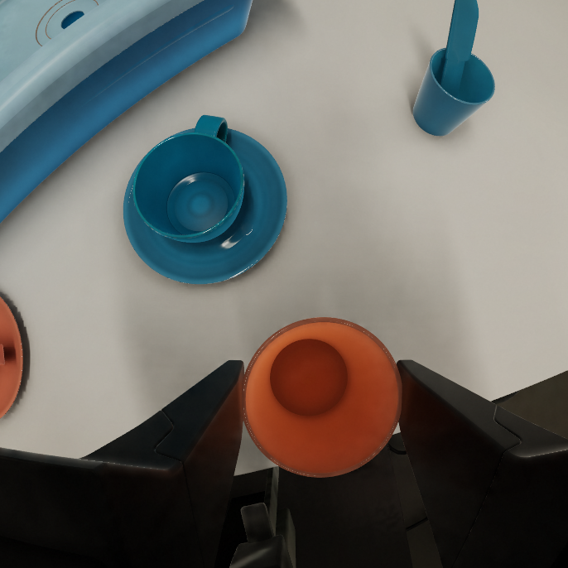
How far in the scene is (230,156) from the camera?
0.690 feet

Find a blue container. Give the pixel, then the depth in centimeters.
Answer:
(189,169), 23.7 centimeters

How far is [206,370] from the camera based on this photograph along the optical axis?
23.5 centimetres

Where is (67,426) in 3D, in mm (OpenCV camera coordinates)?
(-140, 90, 230)

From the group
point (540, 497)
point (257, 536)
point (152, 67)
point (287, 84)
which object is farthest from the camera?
point (287, 84)

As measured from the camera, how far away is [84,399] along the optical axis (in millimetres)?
232

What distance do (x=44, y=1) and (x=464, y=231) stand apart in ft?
1.139

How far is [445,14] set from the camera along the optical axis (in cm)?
26.8

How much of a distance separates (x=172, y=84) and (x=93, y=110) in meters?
0.061

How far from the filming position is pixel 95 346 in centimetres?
23.7

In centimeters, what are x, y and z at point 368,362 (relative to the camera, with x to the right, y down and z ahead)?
(2.5, 2.3, 12.0)

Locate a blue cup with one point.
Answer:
(440,117)

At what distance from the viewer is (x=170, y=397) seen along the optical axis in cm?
23.3

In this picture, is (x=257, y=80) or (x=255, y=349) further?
(x=257, y=80)

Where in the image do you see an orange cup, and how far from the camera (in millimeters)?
[308,397], 149 millimeters

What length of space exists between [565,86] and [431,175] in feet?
0.559

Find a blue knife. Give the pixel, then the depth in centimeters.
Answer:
(461, 26), 18.9 centimeters

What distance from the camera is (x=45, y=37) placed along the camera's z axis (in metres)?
0.222

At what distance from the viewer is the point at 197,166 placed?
236 mm

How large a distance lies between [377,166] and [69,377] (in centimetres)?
23.7

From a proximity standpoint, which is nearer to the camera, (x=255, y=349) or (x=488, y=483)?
(x=488, y=483)
